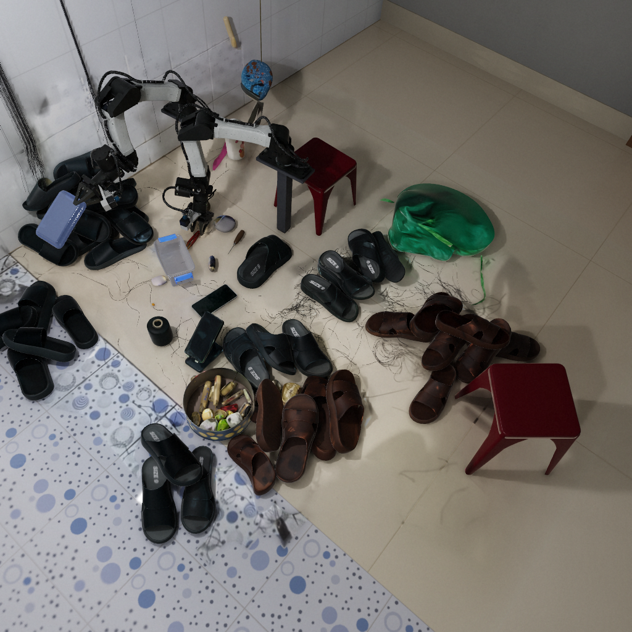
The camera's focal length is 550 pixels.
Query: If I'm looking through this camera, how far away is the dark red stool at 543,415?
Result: About 5 ft.
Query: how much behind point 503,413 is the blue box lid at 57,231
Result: About 1 ft further away.
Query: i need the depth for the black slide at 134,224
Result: Estimated at 7 ft.
